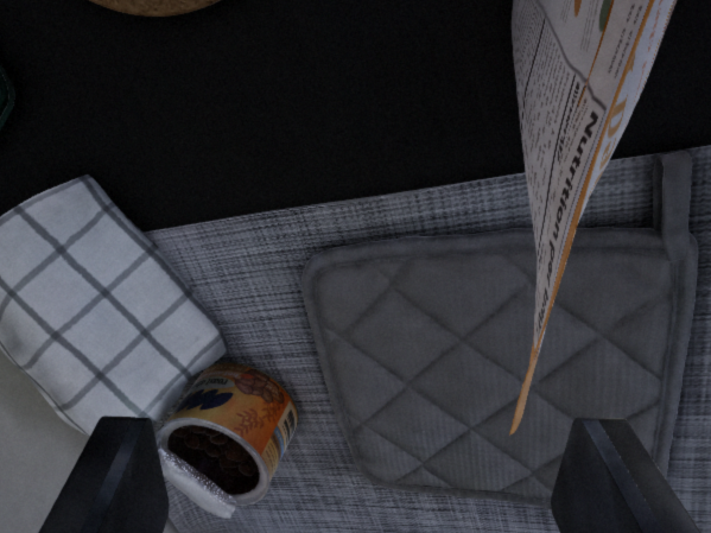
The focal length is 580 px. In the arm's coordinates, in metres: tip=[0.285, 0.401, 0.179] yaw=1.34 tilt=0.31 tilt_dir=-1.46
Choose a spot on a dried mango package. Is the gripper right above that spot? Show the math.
Dried mango package: at (590, 14)
Going straight down, the gripper lands at: (480, 86)
Offset right in the image ≈ 0.028 m
Offset up in the image ≈ 0.052 m
Image right, in the arm's axes = (cos(yaw), sin(yaw)) = (cos(1.34), sin(1.34)) = (0.229, 0.973)
Image up, in the arm's axes = (-sin(yaw), cos(yaw)) = (-0.973, 0.229)
Move = offset right * image right + offset up * image up = 0.028 * (0.229, 0.973) + 0.052 * (-0.973, 0.229) = (-0.044, 0.039) m
Goal = tip + move = (0.285, 0.401) + (-0.044, 0.039) = (0.241, 0.440) m
Distance to move = sqrt((-0.044)^2 + 0.039^2) = 0.059 m
Lined up (within 0.02 m)? 0.059 >= 0.02, so no
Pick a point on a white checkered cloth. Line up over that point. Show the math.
White checkered cloth: at (86, 357)
Going straight down, the gripper lands at: (480, 86)
Offset right in the image ≈ -0.214 m
Offset up in the image ≈ -0.164 m
Image right, in the arm's axes = (cos(yaw), sin(yaw)) = (cos(1.34), sin(1.34)) = (0.229, 0.973)
Image up, in the arm's axes = (-sin(yaw), cos(yaw)) = (-0.973, 0.229)
Move = offset right * image right + offset up * image up = -0.214 * (0.229, 0.973) + (-0.164) * (-0.973, 0.229) = (0.111, -0.246) m
Goal = tip + move = (0.285, 0.401) + (0.111, -0.246) = (0.396, 0.155) m
Distance to move = sqrt(0.111^2 + (-0.246)^2) = 0.270 m
Lined up to begin with (within 0.02 m)? 0.270 >= 0.02, so no
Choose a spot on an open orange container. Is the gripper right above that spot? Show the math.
Open orange container: at (258, 422)
Going straight down, the gripper lands at: (480, 86)
Offset right in the image ≈ -0.110 m
Offset up in the image ≈ -0.214 m
Image right, in the arm's axes = (cos(yaw), sin(yaw)) = (cos(1.34), sin(1.34)) = (0.229, 0.973)
Image up, in the arm's axes = (-sin(yaw), cos(yaw)) = (-0.973, 0.229)
Move = offset right * image right + offset up * image up = -0.110 * (0.229, 0.973) + (-0.214) * (-0.973, 0.229) = (0.183, -0.156) m
Goal = tip + move = (0.285, 0.401) + (0.183, -0.156) = (0.468, 0.245) m
Distance to move = sqrt(0.183^2 + (-0.156)^2) = 0.240 m
Lined up (within 0.02 m)? 0.240 >= 0.02, so no
